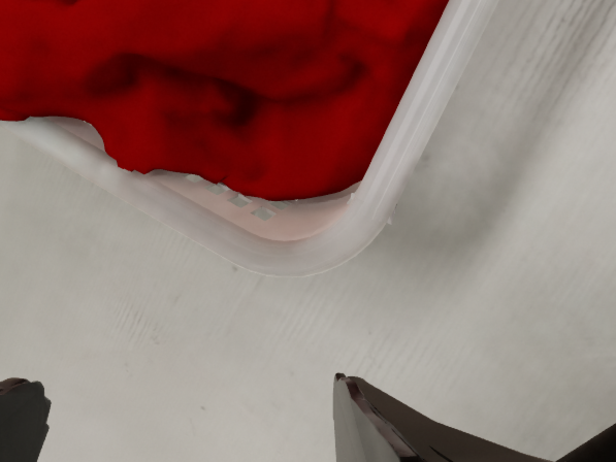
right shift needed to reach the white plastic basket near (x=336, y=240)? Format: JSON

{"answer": true}

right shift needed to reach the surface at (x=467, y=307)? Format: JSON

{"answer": true}

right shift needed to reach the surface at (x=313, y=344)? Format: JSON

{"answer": true}

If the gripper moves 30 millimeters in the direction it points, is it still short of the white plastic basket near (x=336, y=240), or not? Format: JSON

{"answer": true}

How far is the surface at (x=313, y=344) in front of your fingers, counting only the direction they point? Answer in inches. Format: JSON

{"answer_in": 6.3}

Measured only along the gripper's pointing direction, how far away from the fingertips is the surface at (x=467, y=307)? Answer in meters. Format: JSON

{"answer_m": 0.144}

